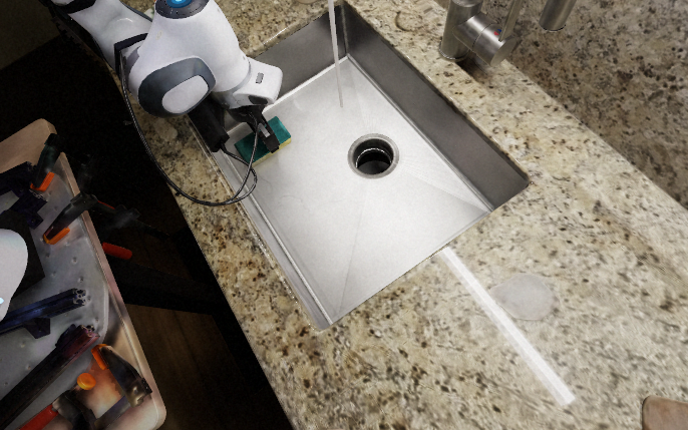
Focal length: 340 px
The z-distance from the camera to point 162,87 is 458 mm.
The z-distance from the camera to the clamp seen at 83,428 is 466 mm.
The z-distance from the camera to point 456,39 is 561 mm.
